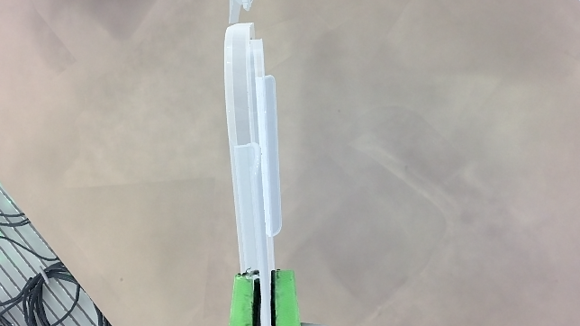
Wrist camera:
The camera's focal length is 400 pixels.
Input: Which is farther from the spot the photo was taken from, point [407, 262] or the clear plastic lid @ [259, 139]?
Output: point [407, 262]
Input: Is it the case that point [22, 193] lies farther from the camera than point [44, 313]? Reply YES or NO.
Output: NO
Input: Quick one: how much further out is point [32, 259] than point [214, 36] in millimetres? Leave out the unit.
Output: 235
